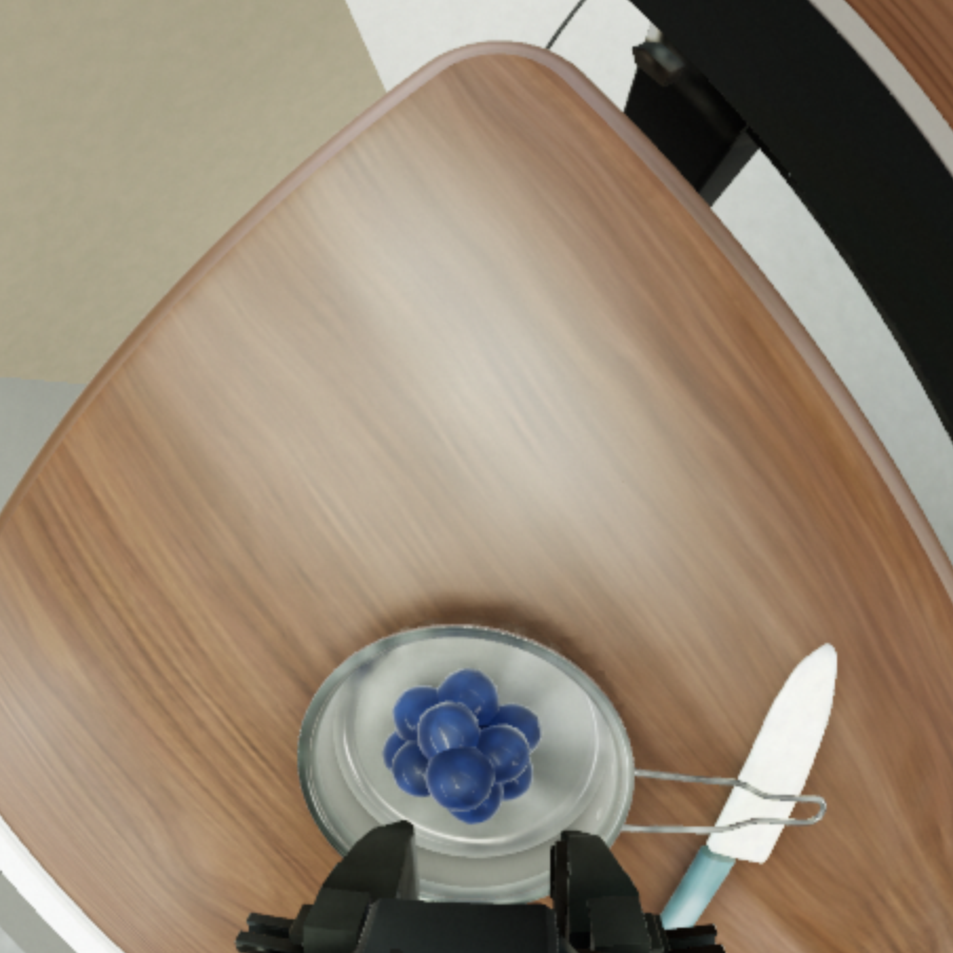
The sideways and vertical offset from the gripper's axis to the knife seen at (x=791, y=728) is 0.100 m right and 0.013 m up.
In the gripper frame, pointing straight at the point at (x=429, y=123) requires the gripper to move up.
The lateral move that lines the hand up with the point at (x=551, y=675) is 0.019 m right.
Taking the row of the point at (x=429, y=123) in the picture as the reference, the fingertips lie below it.
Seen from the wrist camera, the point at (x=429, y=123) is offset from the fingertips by 0.020 m left.
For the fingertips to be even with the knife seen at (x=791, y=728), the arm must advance 0.043 m.
